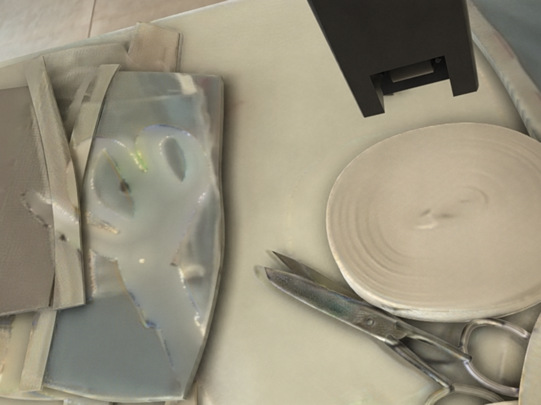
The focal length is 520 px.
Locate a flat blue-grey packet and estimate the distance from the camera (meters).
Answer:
[137,154], 0.327 meters

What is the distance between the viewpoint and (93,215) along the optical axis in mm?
314

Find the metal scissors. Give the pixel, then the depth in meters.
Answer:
[301, 287], 0.262 meters

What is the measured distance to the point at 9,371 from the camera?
0.287 meters

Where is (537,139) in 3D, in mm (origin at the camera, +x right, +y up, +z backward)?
(132, 31, -260)

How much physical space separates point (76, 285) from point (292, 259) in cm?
12.2

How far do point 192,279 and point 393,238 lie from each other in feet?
0.353

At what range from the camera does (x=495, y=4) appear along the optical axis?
12.05 inches

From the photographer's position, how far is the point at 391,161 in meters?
0.264

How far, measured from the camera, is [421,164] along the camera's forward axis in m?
0.258

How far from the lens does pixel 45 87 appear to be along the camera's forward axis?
377 mm

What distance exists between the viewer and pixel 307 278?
0.266 m

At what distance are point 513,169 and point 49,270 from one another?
254 millimetres

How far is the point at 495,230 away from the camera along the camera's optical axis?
0.234 metres

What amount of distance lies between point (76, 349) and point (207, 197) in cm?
10.8

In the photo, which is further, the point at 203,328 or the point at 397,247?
the point at 203,328

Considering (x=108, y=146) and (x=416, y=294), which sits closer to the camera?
(x=416, y=294)

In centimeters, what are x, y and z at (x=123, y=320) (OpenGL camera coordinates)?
(-7.8, -6.3, -27.5)

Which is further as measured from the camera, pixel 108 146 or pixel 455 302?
pixel 108 146
